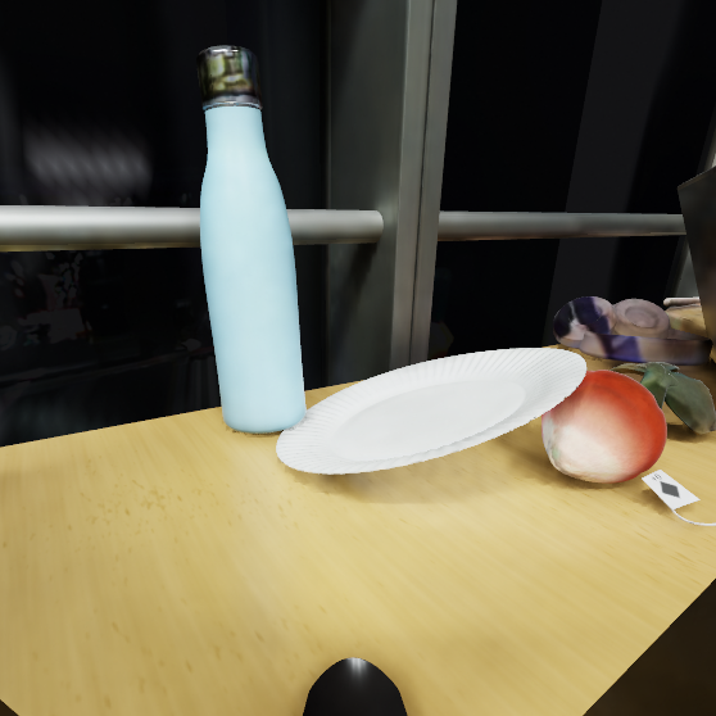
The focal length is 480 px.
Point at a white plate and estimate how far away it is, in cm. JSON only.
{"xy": [474, 398], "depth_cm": 36.6}
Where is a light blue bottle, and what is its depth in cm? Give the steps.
Pixel: (259, 282)
Endpoints: (233, 106), (265, 433)
Size in the image = √((265 - 233)² + (433 - 106)²) = 329 px
Real size ≈ 22.6 cm
Distance from the camera = focal length × real size / size in the image = 480 × 22.6 / 329 = 33.0 cm
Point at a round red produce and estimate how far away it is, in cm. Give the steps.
Pixel: (587, 438)
Endpoints: (597, 371), (653, 465)
Size in the image = √((653 - 597)² + (465 - 371)²) = 109 px
Real size ≈ 6.8 cm
Distance from the camera = focal length × real size / size in the image = 480 × 6.8 / 109 = 29.9 cm
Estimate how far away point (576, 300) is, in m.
0.667
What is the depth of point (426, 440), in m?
0.319
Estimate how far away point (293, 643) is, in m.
0.200
